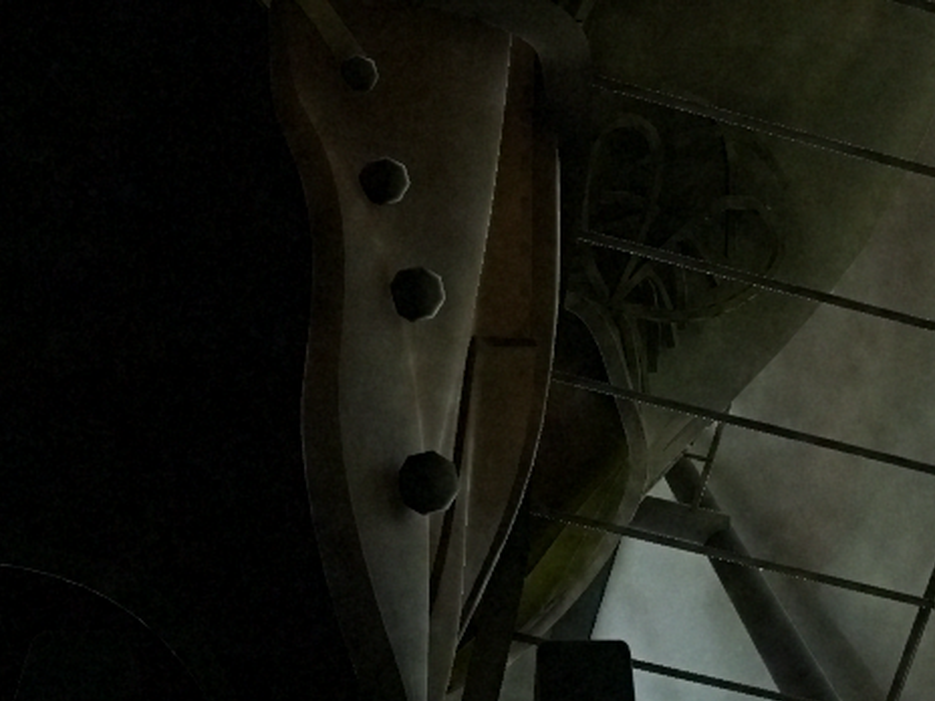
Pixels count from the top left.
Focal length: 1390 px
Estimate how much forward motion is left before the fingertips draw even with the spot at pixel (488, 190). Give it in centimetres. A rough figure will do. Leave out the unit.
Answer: 8
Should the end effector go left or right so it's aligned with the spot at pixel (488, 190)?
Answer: right
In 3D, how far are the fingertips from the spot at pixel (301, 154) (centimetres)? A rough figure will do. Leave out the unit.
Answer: 5
